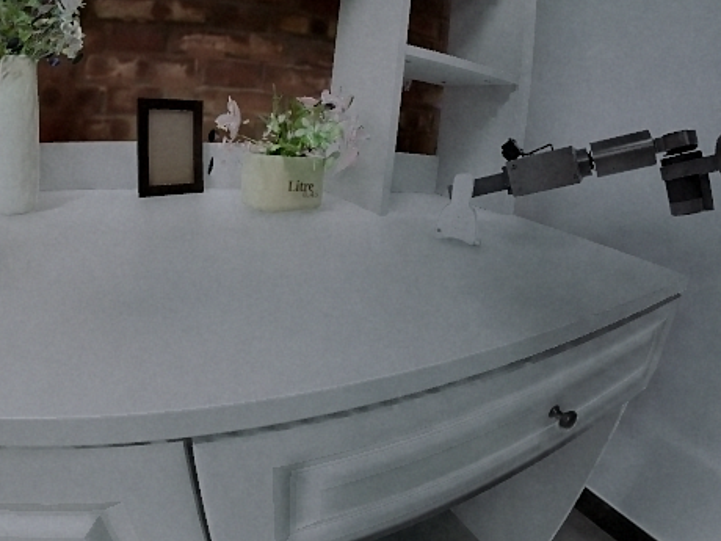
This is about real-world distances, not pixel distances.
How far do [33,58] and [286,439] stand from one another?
53.3 cm

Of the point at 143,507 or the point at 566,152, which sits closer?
the point at 143,507

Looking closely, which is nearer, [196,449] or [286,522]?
[196,449]

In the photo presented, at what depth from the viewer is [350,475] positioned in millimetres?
244

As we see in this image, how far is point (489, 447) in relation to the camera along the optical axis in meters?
0.311

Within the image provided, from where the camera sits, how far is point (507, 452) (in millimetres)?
345

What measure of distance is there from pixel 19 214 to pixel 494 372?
1.846 feet

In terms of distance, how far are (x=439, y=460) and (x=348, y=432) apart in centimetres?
9.8

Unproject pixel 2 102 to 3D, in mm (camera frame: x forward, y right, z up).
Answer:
(342, -438, 190)

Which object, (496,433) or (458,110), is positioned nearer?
(496,433)

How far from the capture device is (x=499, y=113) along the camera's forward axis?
0.713 metres

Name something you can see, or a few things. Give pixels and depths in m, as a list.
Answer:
- pale green flower planter [273, 181]: 0.534 m
- light grey angular block [460, 215]: 0.496 m
- tall white vase [16, 69]: 0.341 m

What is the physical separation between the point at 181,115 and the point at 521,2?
2.090ft

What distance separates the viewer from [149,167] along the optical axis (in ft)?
1.869

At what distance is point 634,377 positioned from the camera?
46.9 cm

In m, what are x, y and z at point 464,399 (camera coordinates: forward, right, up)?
(0.267, 0.070, -0.087)

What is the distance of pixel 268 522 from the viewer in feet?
0.741

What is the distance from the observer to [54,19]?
0.320 m
